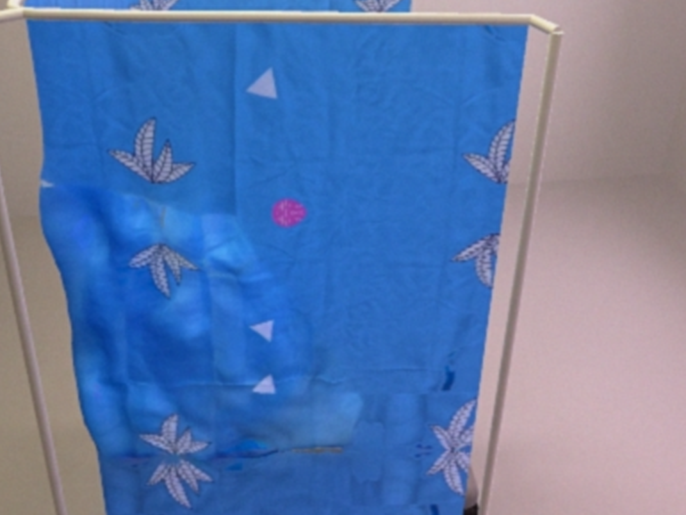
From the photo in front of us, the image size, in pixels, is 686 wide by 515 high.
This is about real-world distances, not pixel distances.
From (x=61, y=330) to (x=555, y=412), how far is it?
6.349 ft

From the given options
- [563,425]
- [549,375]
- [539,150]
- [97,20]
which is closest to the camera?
[97,20]

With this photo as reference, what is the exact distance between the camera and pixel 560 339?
11.791ft

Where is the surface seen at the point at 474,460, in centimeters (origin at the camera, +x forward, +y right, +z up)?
(299.0, 44.4, -68.4)

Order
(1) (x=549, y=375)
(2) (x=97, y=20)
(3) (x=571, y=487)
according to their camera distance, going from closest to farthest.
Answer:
1. (2) (x=97, y=20)
2. (3) (x=571, y=487)
3. (1) (x=549, y=375)

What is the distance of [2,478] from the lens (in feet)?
9.437

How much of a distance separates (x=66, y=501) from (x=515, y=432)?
1509 millimetres

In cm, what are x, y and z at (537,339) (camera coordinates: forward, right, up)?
(359.0, 78.6, -33.2)

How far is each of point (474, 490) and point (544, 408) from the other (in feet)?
2.346

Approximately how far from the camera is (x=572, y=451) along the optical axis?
3.037 metres

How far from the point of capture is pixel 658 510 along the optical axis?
110.80 inches

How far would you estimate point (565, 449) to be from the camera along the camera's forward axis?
304.3cm

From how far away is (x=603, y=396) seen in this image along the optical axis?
10.802 feet

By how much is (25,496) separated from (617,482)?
190.2 centimetres

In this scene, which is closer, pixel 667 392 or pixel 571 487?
pixel 571 487

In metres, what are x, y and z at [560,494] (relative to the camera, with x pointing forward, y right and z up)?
(2.865, 0.704, -0.767)

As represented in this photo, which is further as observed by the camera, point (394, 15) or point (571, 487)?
point (571, 487)

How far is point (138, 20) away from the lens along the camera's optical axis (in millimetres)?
1437

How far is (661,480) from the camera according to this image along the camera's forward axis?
292.9 cm

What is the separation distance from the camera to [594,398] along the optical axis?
328.2cm

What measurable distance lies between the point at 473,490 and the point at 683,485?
802 mm

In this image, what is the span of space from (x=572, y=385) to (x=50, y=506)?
188.1 cm
